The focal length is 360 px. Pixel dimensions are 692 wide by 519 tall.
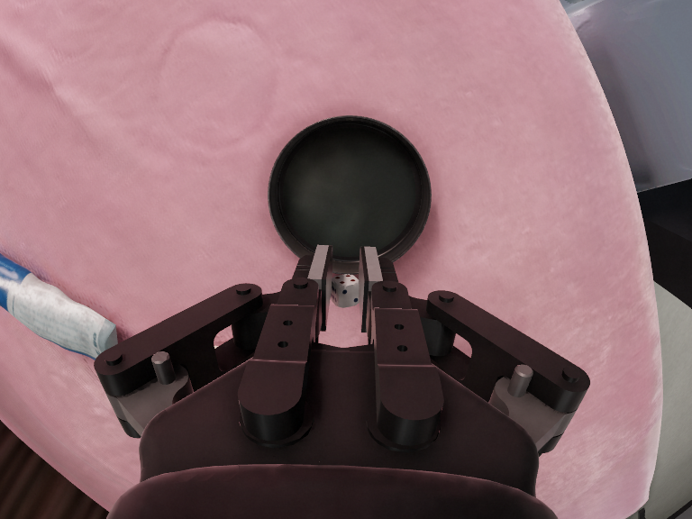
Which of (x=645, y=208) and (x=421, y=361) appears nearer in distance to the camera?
(x=421, y=361)

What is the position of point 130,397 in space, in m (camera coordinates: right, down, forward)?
(-0.054, 0.034, 0.073)

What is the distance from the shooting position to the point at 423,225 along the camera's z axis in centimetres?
17.8

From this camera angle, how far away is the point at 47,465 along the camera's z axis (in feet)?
1.12

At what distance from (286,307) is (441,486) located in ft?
0.23

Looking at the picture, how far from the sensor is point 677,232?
1.108 ft

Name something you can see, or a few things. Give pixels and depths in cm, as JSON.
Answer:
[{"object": "white die", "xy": [344, 295], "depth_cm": 15.6}]

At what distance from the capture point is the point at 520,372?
77 millimetres

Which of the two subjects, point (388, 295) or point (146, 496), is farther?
point (388, 295)

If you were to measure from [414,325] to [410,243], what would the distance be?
0.10 m

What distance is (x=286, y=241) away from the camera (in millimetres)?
184

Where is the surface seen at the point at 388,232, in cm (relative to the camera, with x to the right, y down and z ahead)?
(2.3, -1.4, 19.1)

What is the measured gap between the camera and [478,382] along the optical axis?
96 mm

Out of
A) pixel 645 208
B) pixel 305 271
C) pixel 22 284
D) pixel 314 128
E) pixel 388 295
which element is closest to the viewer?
pixel 388 295

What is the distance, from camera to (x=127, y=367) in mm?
73

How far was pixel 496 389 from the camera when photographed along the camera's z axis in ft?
0.27

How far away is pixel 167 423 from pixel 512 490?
63mm

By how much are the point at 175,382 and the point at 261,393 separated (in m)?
0.04
